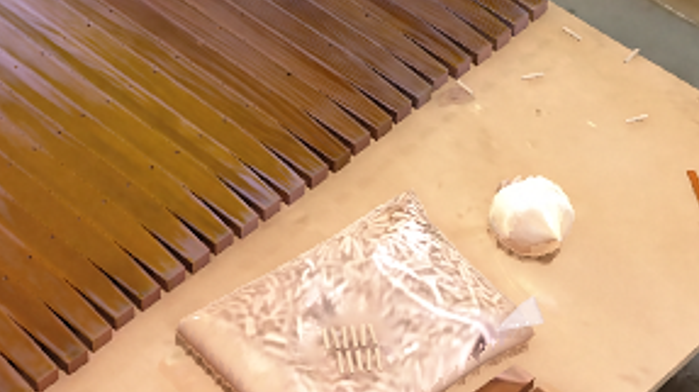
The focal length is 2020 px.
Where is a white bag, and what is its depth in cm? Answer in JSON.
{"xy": [544, 203], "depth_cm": 238.8}
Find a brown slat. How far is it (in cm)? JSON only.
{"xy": [210, 120], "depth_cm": 256.1}
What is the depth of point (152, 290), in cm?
237.1
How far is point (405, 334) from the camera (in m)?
2.303
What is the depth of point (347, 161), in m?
2.539
